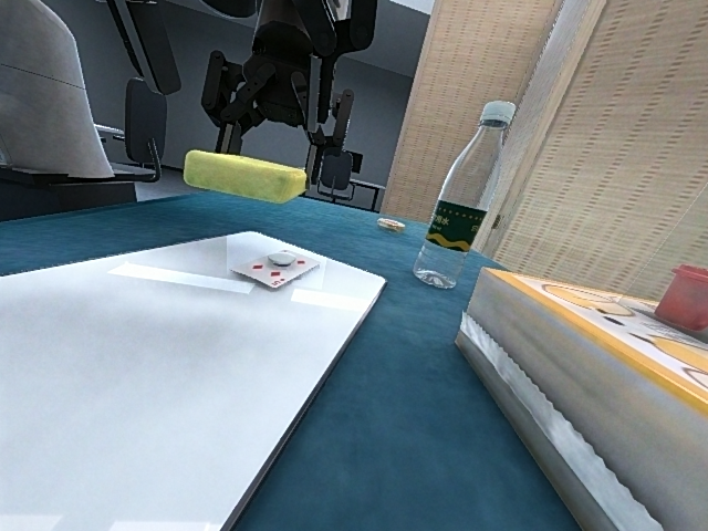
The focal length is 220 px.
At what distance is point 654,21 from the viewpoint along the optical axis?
0.49 metres

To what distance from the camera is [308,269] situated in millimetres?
243

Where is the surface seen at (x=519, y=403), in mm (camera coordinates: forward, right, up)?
(126, 95, -79)

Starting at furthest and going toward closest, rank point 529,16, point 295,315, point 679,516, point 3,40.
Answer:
point 529,16 → point 3,40 → point 295,315 → point 679,516

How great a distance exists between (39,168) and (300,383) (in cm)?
56.4

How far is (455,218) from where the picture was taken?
10.38 inches

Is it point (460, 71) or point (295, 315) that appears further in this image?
point (460, 71)

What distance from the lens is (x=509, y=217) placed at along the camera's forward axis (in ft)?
2.37

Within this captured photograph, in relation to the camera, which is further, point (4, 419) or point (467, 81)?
point (467, 81)

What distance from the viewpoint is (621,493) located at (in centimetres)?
7.8

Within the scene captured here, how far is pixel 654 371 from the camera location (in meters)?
0.08

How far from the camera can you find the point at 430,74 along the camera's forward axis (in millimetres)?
1063

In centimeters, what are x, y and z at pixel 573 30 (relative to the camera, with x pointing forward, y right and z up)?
(61.3, 61.8, 66.1)

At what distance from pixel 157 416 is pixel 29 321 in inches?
4.07

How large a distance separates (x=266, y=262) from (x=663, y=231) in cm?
88.2

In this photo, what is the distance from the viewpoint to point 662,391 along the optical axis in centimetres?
7.8

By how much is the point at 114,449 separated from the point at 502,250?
0.90 metres
